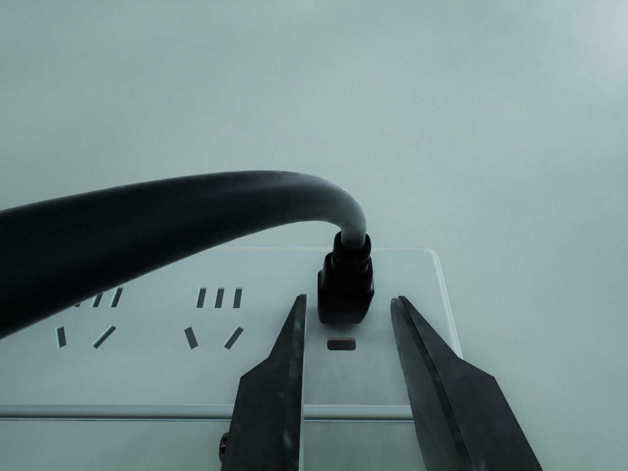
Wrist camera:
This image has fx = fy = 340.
The distance of the usb cable plug at [350, 284] from the black usb cable at [129, 234] is about seventy-five millimetres.
The image puts the black usb cable at [129, 234] at a depth of eighteen millimetres.
The image puts the usb cable plug at [350, 284] at a depth of eighty-nine millimetres.
Of the spot at pixel [340, 352] and the spot at pixel [242, 118], the camera is closer to the spot at pixel [340, 352].
From the viewpoint of this photo, the spot at pixel [63, 270] is fifteen millimetres away.
From where the picture was taken, the spot at pixel [13, 449] is about ninety-seven millimetres away.
The camera's distance to the spot at pixel [173, 367] comes out to one hundred six millimetres.
The image puts the spot at pixel [527, 362] at a depth of one hundred twelve millimetres.
